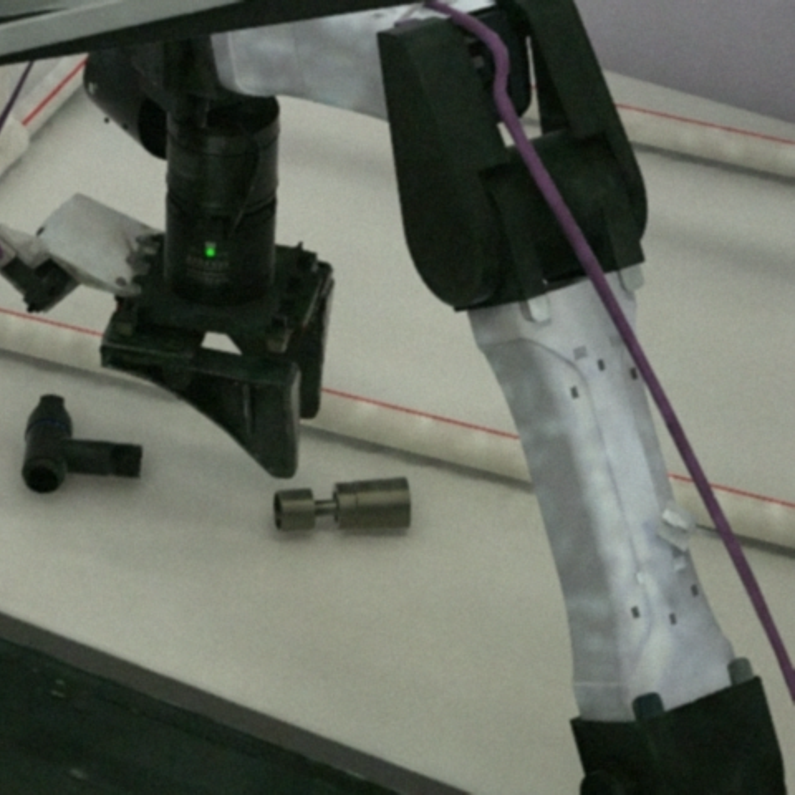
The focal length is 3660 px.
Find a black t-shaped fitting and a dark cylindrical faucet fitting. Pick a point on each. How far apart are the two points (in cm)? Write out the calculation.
Black t-shaped fitting: at (55, 433), depth ~ 203.4 cm
Dark cylindrical faucet fitting: at (368, 509), depth ~ 198.9 cm
Gap across the image ~ 17.8 cm
Depth gap = 203.4 - 198.9 = 4.5 cm
Straight-line distance = sqrt(gap across the image**2 + depth gap**2) = sqrt(17.8**2 + 4.5**2) = 18.4 cm
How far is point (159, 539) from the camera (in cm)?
199.5
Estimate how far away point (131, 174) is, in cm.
231.7
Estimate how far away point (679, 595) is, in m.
1.631
